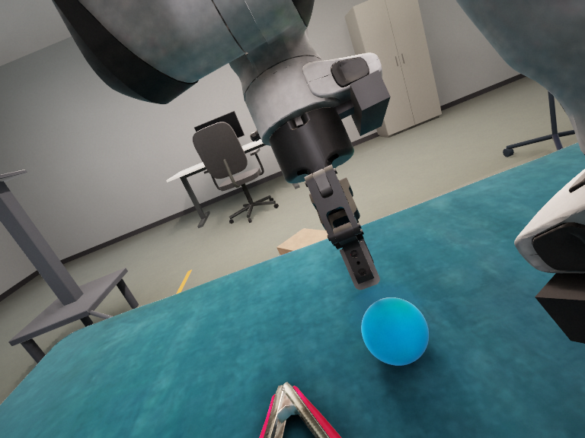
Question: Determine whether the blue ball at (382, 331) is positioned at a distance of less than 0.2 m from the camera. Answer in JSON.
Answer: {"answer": false}

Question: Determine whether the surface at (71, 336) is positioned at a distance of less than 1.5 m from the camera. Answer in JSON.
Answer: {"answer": true}

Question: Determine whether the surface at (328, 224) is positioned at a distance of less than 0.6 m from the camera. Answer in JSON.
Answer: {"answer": true}

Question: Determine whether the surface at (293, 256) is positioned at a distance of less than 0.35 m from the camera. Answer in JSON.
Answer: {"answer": false}

